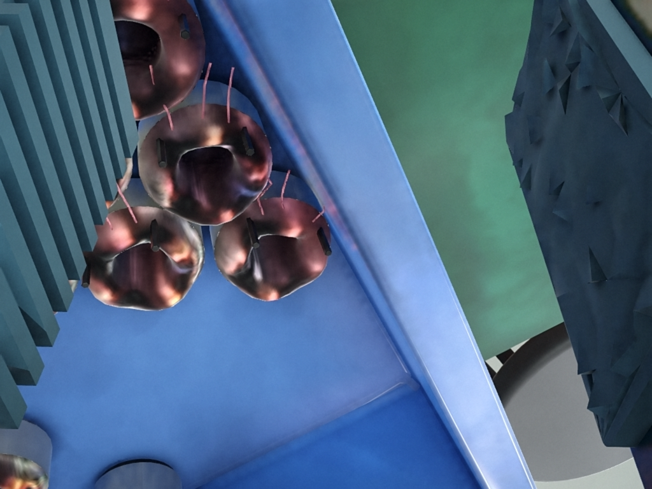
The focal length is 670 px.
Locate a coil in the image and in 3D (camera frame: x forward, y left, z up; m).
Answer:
(280, 239), at (0.215, 0.015, 0.002)

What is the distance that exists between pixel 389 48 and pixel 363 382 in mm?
141

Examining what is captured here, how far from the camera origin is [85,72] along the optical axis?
6.3 centimetres

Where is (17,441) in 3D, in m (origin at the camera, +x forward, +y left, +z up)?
(0.232, 0.107, -0.069)

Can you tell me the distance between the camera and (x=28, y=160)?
0.176ft

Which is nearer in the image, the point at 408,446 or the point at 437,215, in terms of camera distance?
the point at 437,215

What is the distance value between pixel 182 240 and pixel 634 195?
0.153 m

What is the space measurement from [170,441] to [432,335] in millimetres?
150

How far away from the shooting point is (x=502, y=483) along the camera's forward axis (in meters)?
0.217

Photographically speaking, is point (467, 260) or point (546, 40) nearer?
point (546, 40)

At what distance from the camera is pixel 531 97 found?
68mm

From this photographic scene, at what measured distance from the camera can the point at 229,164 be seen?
18.8cm

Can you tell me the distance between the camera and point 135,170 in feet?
0.648

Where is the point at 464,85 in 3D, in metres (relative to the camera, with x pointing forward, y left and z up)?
(0.211, -0.044, 0.050)

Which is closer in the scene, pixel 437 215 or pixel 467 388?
pixel 467 388

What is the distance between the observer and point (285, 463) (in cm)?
28.4

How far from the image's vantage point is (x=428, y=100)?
0.693ft

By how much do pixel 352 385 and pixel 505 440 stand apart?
0.287 ft
